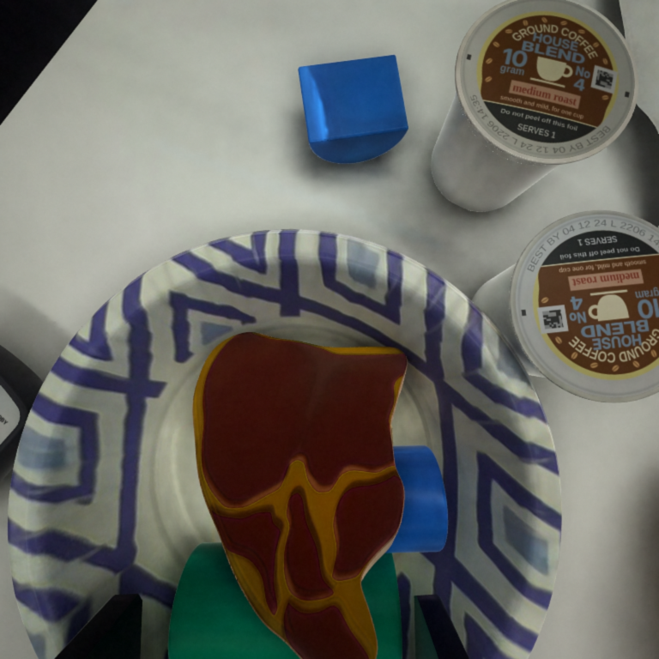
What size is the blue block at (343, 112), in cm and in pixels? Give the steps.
Physical size ≈ 3.5 cm
Edges: (305, 118), (404, 103)
Apparent size = √((404 − 305)² + (118 − 103)²) = 100 px
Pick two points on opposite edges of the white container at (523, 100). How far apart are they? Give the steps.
Physical size ≈ 4.7 cm
Edges: (478, 19), (560, 164)
Apparent size = √((560 − 478)² + (164 − 19)²) = 167 px
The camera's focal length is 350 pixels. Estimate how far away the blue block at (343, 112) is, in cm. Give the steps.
Depth = focal length × physical size / apparent size = 350 × 3.5 / 100 = 12.2 cm
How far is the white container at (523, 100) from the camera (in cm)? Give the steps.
Depth = focal length × physical size / apparent size = 350 × 4.7 / 167 = 9.9 cm
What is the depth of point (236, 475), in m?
0.086
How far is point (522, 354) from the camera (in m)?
0.100
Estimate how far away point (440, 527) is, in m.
0.092
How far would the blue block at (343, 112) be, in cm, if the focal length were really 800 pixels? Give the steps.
Depth = focal length × physical size / apparent size = 800 × 3.5 / 100 = 28.0 cm
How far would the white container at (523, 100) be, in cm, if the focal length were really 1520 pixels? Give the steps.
Depth = focal length × physical size / apparent size = 1520 × 4.7 / 167 = 42.8 cm
